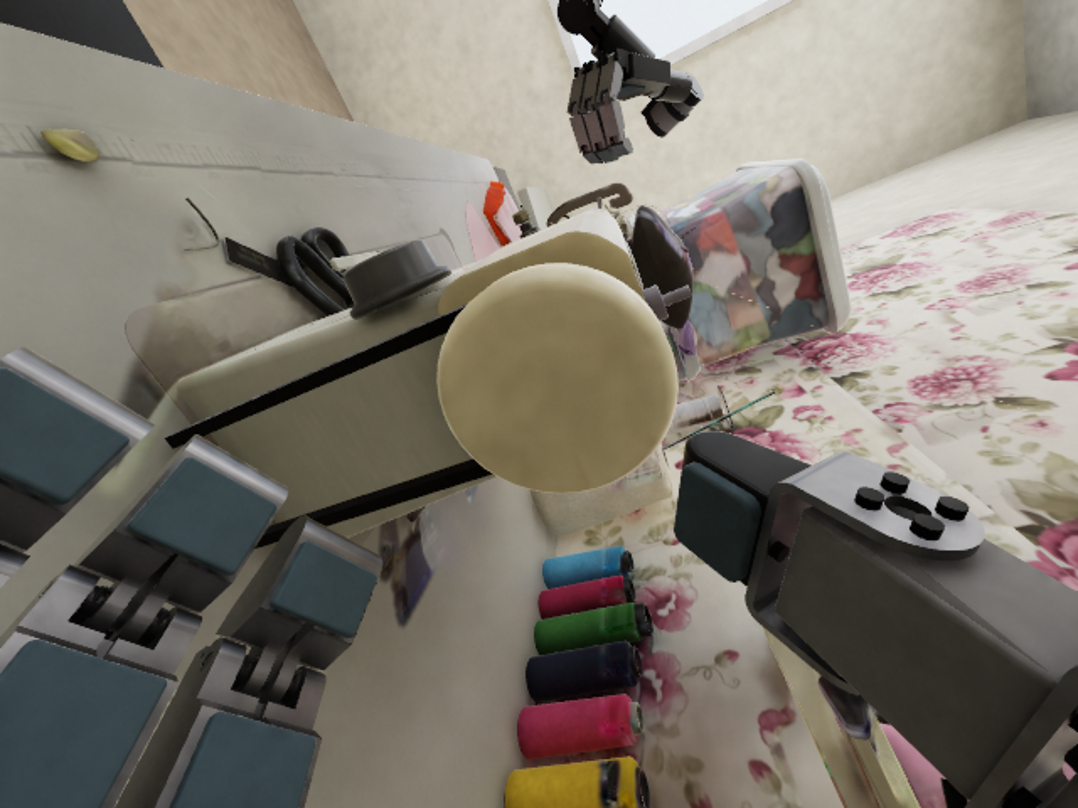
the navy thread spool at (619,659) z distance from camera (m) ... 0.417
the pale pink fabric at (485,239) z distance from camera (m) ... 0.811
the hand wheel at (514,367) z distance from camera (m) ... 0.142
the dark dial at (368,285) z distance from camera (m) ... 0.192
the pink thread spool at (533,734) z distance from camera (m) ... 0.391
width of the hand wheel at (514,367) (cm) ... 7.4
